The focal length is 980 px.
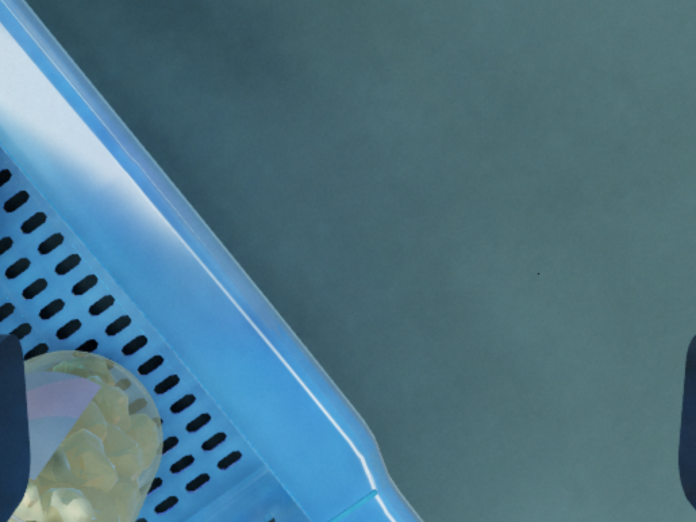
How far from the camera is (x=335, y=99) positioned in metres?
0.276

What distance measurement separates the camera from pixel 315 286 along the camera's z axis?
0.941 ft

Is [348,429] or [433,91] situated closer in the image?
[348,429]

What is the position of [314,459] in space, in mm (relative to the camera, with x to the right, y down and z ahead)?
(-6, 37, 184)

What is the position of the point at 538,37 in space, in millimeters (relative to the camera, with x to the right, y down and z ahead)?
(53, -62, 274)

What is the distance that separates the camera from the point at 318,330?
28.9 cm

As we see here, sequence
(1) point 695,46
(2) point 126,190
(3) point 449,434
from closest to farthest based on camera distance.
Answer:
1. (2) point 126,190
2. (1) point 695,46
3. (3) point 449,434

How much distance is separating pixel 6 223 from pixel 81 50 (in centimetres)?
5.3

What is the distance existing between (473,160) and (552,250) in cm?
3.5

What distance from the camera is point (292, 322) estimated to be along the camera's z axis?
289 mm

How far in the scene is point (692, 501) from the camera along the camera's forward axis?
124 millimetres

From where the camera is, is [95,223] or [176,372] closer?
[95,223]

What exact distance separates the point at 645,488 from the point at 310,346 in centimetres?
11.2

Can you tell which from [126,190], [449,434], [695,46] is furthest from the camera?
[449,434]

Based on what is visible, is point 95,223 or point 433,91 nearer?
point 95,223

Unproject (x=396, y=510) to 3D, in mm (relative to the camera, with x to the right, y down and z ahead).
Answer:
(9, 48, 187)

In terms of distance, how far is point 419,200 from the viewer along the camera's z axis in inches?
11.12

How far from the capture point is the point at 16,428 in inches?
4.83

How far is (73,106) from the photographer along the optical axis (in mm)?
170

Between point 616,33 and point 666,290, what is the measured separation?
75 millimetres

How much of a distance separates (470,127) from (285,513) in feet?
0.397

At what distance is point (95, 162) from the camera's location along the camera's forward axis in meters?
0.172

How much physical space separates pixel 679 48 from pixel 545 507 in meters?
0.141
